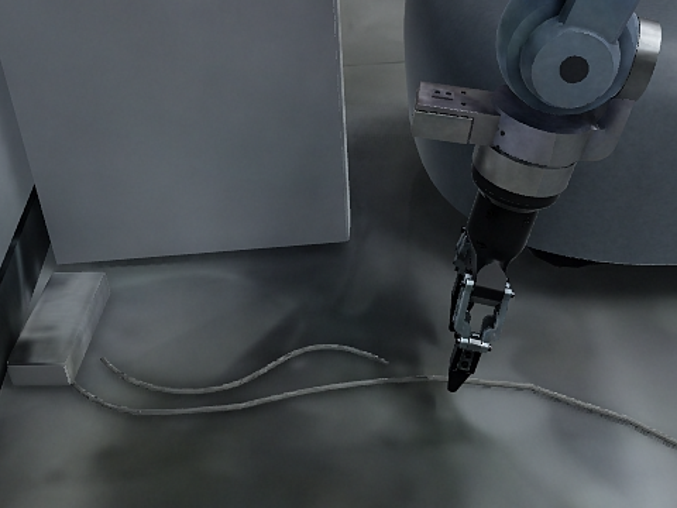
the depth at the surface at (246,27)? 0.841 meters
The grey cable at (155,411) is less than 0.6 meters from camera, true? no
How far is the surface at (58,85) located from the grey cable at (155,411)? 0.317 meters
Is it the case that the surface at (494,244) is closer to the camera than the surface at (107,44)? yes
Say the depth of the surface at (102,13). 0.825 meters
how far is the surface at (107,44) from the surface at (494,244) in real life 0.405 meters
